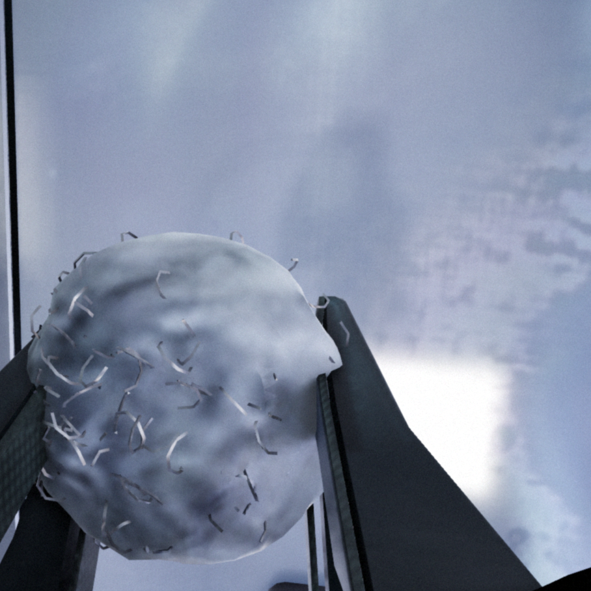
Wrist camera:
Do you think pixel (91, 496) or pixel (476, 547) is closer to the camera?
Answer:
pixel (476, 547)
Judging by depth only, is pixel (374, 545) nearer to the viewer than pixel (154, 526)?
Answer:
yes
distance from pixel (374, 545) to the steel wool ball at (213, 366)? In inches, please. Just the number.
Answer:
1.2
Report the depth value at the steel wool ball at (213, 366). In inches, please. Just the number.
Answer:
3.3
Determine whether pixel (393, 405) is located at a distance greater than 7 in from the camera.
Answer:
no
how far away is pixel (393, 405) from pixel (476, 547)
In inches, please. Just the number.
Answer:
0.9
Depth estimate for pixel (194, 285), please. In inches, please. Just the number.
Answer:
3.4
